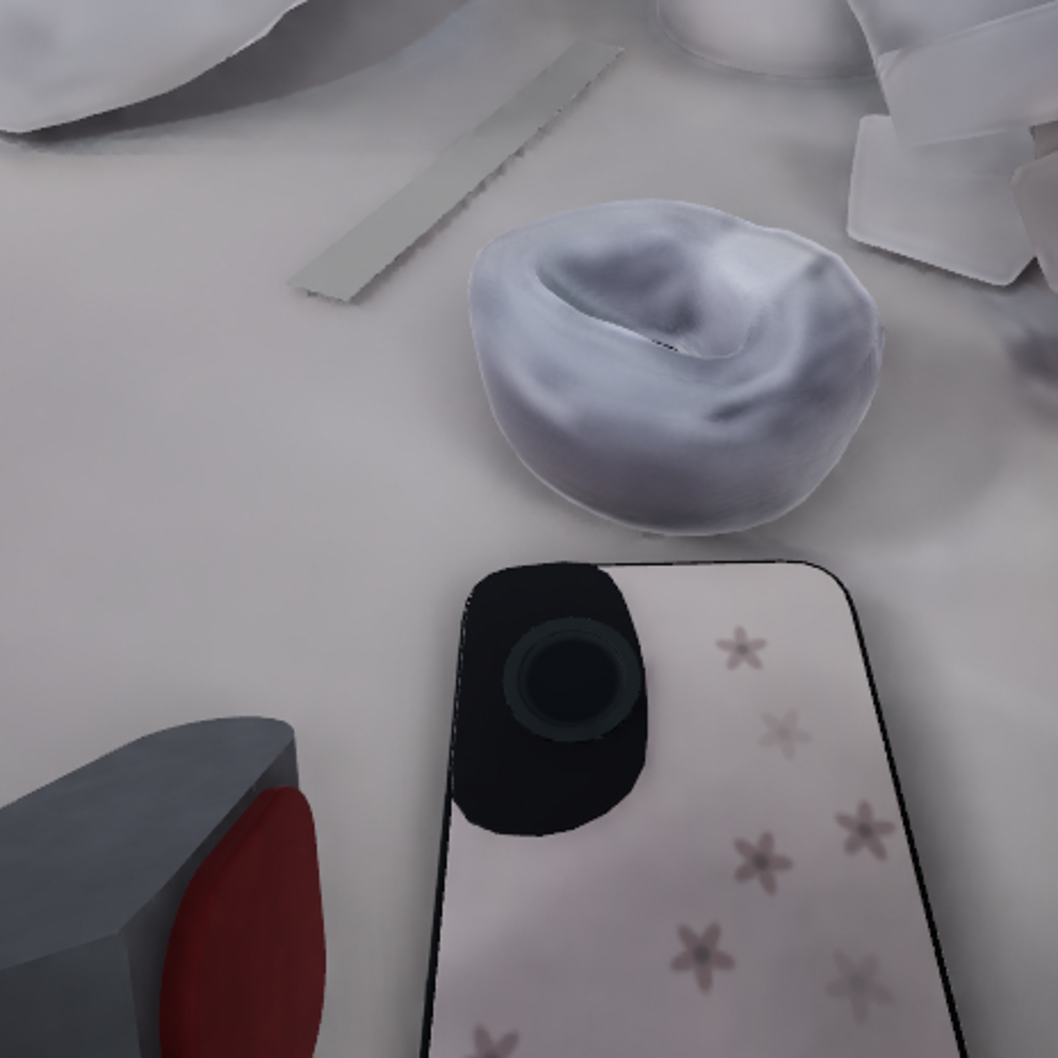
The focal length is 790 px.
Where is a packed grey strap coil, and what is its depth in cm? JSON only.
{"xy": [728, 308], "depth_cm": 18.0}
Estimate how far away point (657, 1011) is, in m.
0.110
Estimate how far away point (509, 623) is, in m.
0.146
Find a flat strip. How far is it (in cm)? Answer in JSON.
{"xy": [411, 220], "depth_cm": 24.9}
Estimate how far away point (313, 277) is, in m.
0.230
